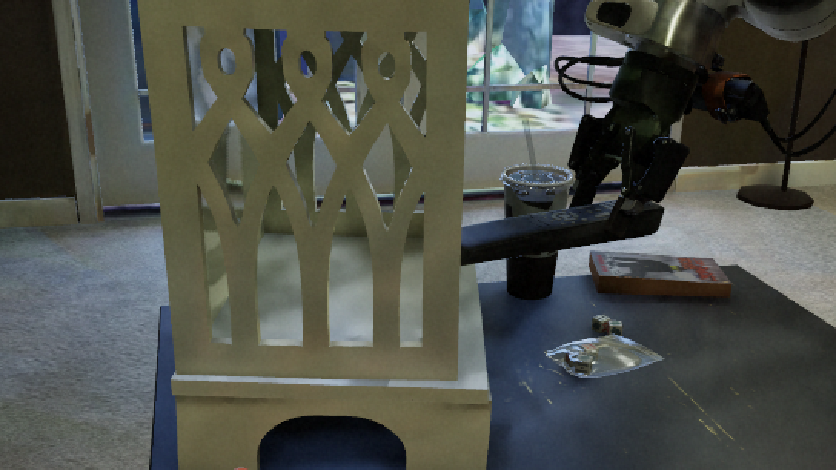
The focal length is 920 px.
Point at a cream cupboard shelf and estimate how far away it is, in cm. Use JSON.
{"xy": [214, 76], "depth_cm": 67.6}
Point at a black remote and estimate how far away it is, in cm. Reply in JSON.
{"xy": [586, 221], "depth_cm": 89.4}
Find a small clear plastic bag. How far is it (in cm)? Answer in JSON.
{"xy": [603, 358], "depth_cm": 98.8}
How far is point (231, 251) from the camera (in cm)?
72.9
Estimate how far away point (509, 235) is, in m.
0.858
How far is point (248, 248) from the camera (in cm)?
72.8
